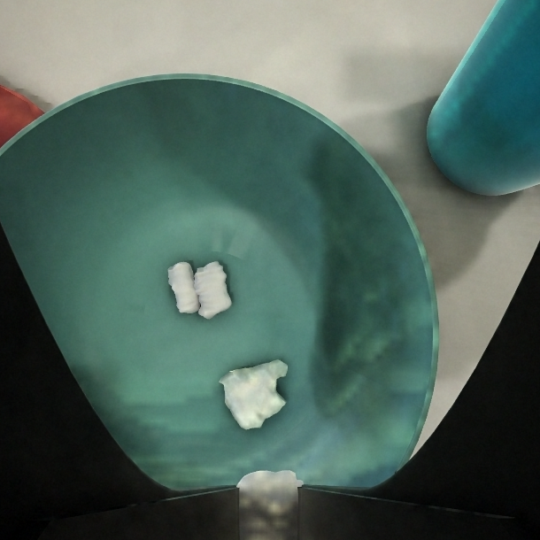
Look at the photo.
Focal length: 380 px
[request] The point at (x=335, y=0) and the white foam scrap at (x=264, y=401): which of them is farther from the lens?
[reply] The point at (x=335, y=0)
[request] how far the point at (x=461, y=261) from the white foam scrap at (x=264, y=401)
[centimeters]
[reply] 12.0 centimeters
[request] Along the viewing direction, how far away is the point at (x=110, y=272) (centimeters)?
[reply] 18.6 centimeters
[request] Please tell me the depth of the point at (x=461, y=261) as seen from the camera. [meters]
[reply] 0.195 meters
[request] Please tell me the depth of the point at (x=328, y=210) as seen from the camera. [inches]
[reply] 6.6 inches
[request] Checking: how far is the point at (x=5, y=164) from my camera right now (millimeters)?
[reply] 133 millimeters
